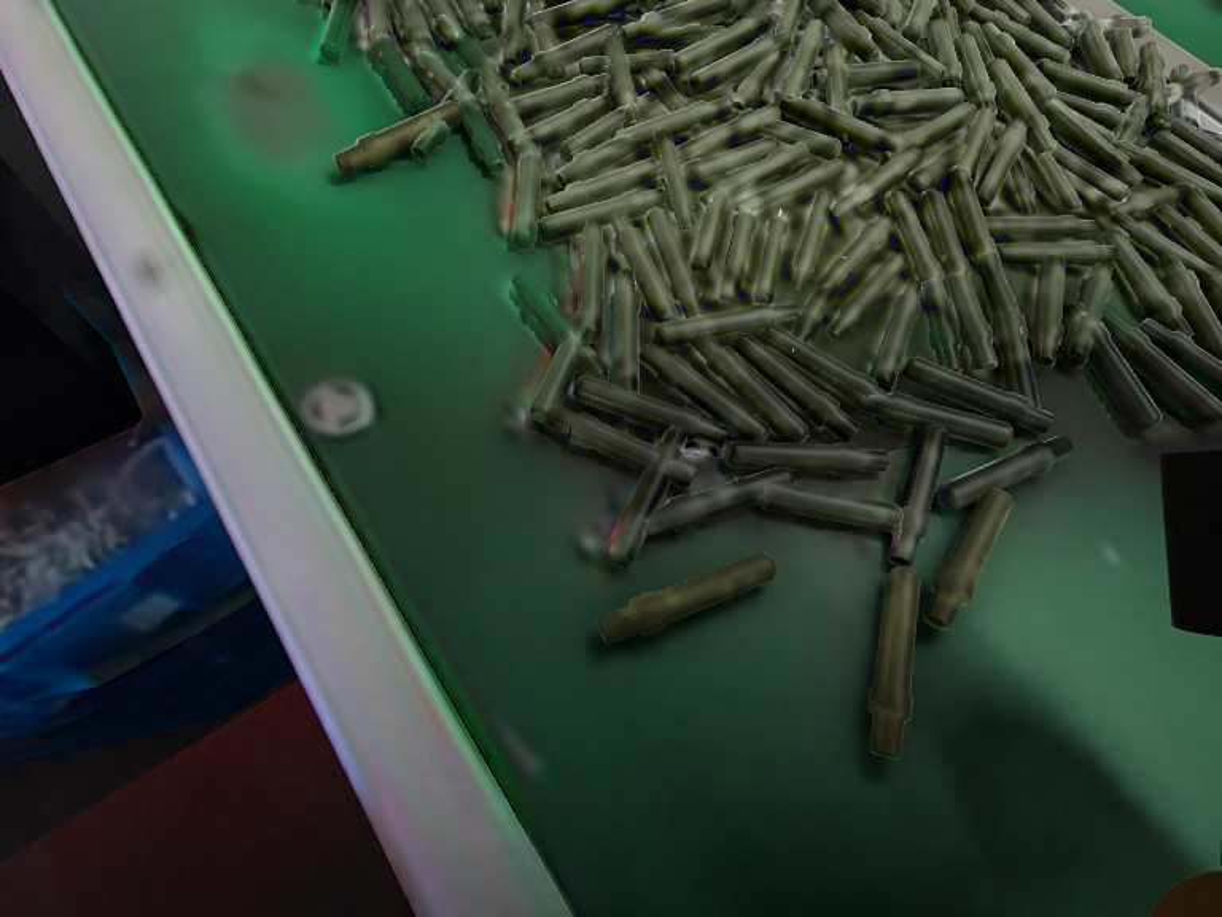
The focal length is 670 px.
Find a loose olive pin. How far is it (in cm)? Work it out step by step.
Pixel: (739, 578)
Edges: (600, 631), (774, 565)
Size in pixels = sqrt((774 - 600)^2 + (631 - 565)^2) = 186 px
Physical size ≈ 3.4 cm
Distance = focal length * physical size / size in pixels = 670 * 3.4 / 186 = 12.2 cm
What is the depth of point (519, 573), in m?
0.12
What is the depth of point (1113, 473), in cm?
14.2
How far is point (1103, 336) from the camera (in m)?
0.15
